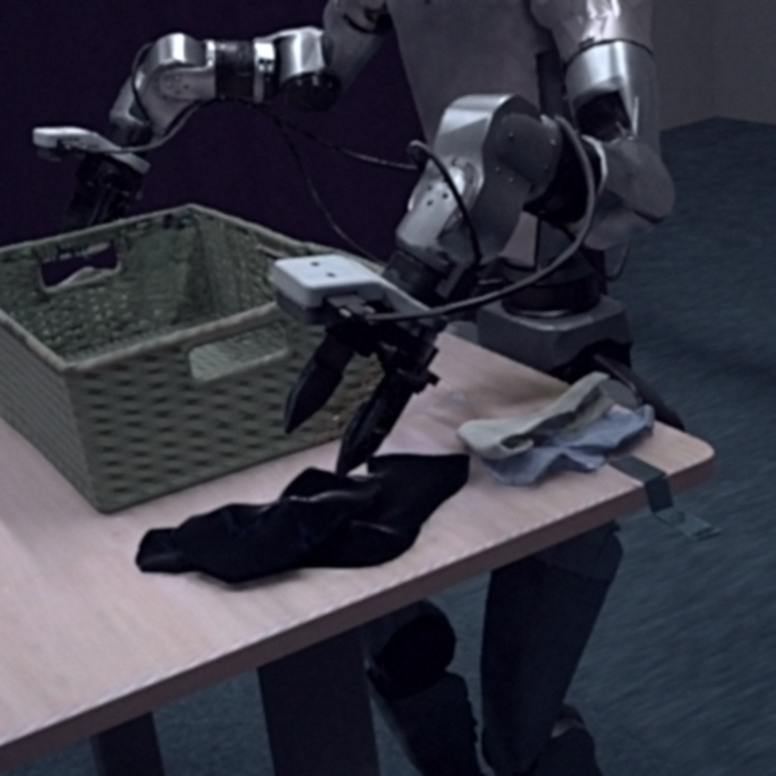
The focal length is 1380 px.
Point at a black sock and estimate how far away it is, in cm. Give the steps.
Pixel: (287, 527)
Edge pixels: (187, 564), (379, 485)
Size in the image = √((379 - 187)² + (564 - 485)²) = 208 px
Physical size ≈ 14.3 cm
Distance = focal length · physical size / size in the image = 1380 · 14.3 / 208 = 94.9 cm
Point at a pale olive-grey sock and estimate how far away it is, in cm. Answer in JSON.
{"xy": [491, 438], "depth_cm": 98.4}
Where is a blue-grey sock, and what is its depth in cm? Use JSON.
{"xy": [597, 442], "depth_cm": 98.7}
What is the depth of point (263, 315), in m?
1.018
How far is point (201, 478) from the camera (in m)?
1.031
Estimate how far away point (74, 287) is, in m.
1.339
